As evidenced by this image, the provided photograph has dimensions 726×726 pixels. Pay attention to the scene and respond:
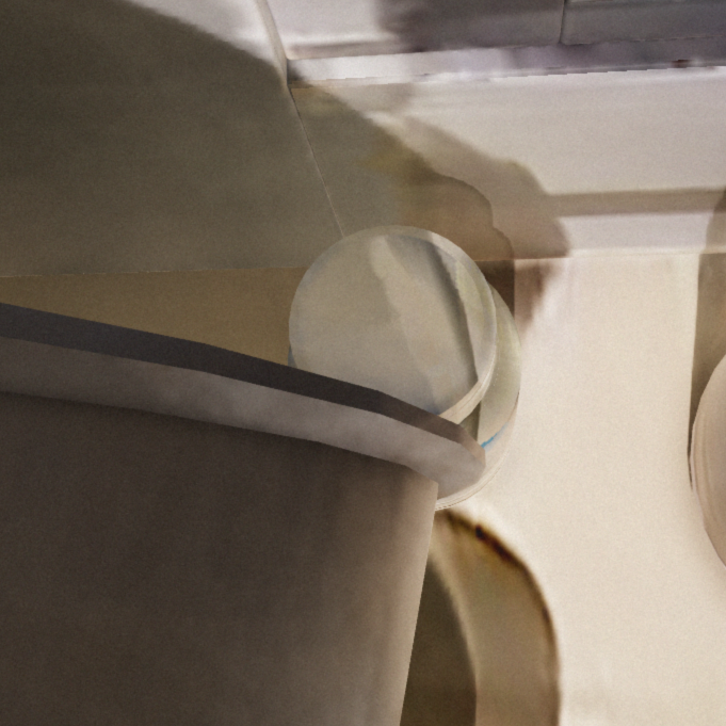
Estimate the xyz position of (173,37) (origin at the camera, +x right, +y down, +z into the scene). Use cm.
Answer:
(-2.6, -4.4, 15.4)

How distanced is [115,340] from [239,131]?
0.117 m

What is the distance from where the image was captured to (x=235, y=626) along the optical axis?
93mm

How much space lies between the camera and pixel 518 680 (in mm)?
233

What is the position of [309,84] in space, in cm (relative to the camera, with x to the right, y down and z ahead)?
(-0.8, -4.1, 16.9)

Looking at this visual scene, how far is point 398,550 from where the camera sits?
4.93 inches

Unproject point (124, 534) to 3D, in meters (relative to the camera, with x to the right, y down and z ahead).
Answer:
(-0.017, 0.012, 0.081)

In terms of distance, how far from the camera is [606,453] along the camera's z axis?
0.789 feet

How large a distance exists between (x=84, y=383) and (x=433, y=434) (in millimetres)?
46

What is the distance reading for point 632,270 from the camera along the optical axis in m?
0.248

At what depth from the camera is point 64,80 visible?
0.545 feet

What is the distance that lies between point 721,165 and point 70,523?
0.501 feet

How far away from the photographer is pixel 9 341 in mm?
67

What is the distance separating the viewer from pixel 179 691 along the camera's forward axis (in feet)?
0.288

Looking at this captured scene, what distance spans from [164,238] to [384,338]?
88 millimetres

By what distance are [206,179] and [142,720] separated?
0.440ft

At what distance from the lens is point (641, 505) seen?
0.237m

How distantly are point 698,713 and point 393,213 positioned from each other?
114mm
